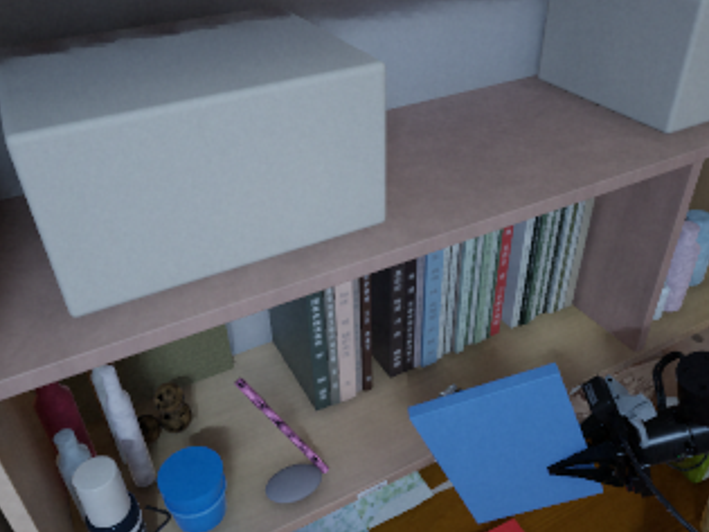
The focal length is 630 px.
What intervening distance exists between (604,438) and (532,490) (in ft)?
0.35

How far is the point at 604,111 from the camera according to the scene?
84.2cm

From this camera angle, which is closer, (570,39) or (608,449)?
(608,449)

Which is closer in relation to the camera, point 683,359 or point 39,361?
point 39,361

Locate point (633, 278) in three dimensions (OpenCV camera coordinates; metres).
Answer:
(0.402, 0.018, 0.902)

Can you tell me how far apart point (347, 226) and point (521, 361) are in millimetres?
456

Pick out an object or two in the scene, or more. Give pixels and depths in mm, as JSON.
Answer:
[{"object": "blue tub", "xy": [178, 476], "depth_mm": 703}, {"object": "bottle", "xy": [138, 449], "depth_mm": 742}, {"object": "cosmetic container", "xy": [102, 481], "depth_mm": 610}, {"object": "book", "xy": [471, 433], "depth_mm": 687}]

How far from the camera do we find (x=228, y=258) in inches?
21.94

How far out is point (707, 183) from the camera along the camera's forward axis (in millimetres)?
1170

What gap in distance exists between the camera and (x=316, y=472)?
0.78 metres

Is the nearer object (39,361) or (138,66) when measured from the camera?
(39,361)

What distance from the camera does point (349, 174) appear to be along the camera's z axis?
22.58 inches

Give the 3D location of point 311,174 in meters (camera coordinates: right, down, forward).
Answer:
(-0.038, -0.081, 0.554)

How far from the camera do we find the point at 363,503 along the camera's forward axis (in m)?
1.28

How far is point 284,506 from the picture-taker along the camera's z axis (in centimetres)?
75.3

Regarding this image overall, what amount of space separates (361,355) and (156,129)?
0.48 metres

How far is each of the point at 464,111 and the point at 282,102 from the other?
0.41 metres

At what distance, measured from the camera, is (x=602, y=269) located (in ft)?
3.13
